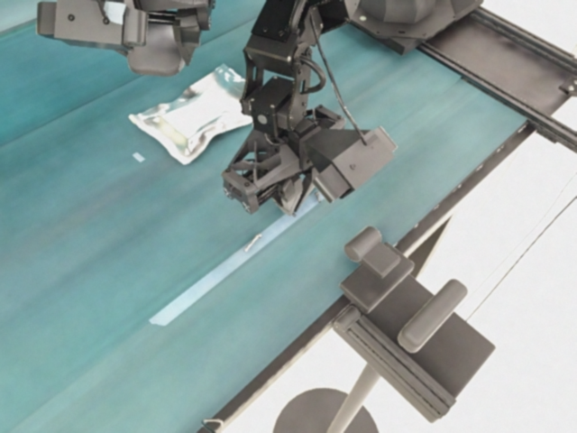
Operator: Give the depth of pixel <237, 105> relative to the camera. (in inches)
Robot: Looks like 28.2 inches.
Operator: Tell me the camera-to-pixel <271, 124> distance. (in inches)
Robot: Close to 17.8 inches.
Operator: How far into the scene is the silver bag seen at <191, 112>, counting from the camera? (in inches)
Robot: Close to 26.8 inches.
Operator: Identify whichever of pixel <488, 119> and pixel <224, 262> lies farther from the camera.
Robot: Pixel <488, 119> is deeper.
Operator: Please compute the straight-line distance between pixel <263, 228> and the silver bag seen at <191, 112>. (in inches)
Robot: The distance is about 8.2 inches.
